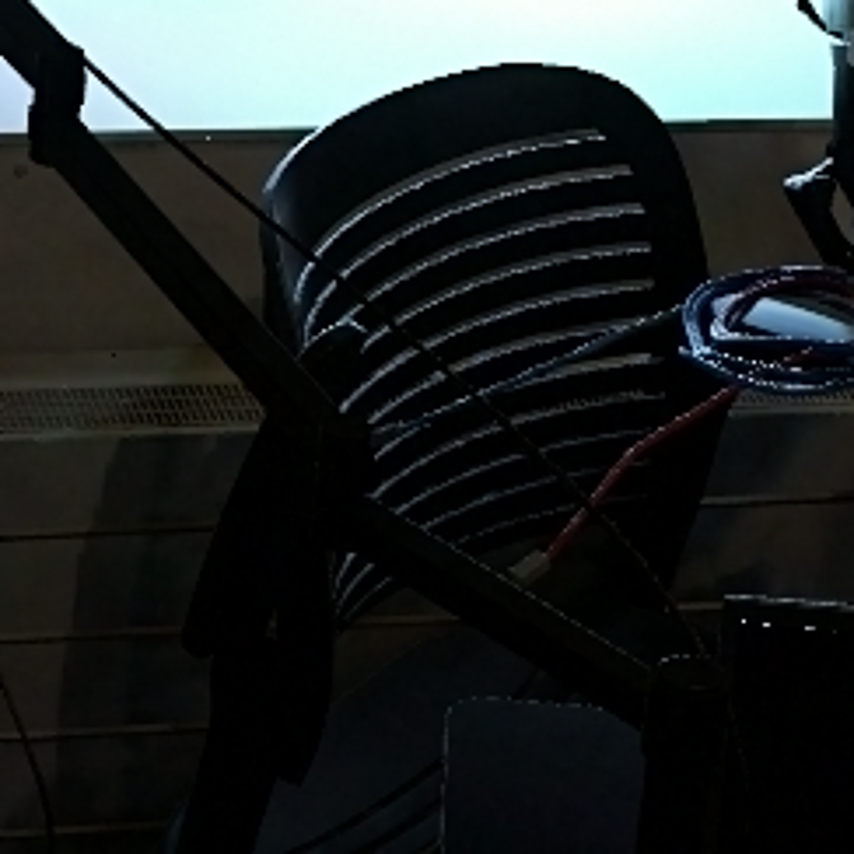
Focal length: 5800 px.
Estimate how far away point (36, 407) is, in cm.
377.2
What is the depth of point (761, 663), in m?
2.64
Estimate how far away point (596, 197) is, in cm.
371.7
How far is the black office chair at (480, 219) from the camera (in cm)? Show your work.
Physical size ≈ 18.0 cm
Edge pixels: (446, 74), (509, 342)
Size in pixels = √((509 - 446)² + (342 - 74)²) = 275 px
Depth = focal length · physical size / size in pixels = 5800 · 18.0 / 275 = 379.6 cm
